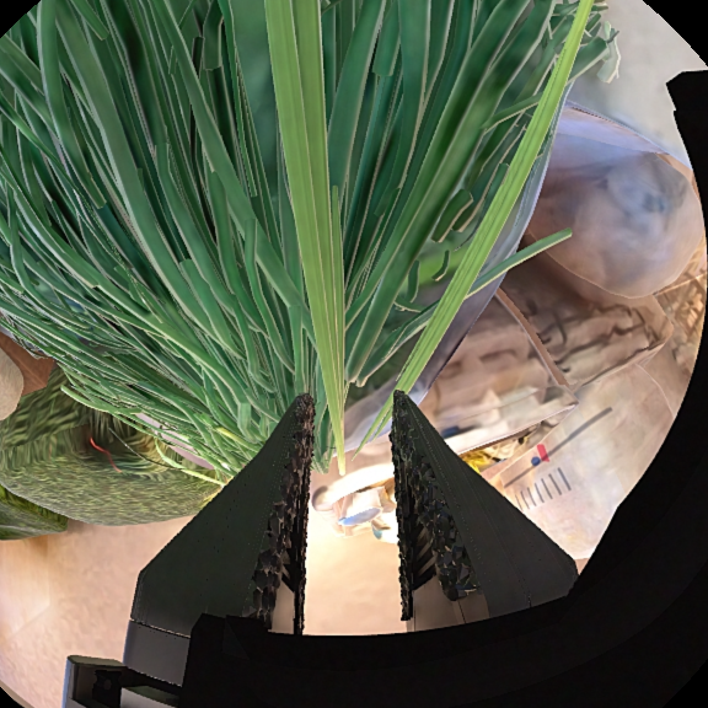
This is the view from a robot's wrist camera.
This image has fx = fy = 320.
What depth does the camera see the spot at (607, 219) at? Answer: about 44.8 cm
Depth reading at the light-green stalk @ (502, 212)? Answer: about 9.6 cm
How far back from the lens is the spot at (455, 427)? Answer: about 44.3 cm
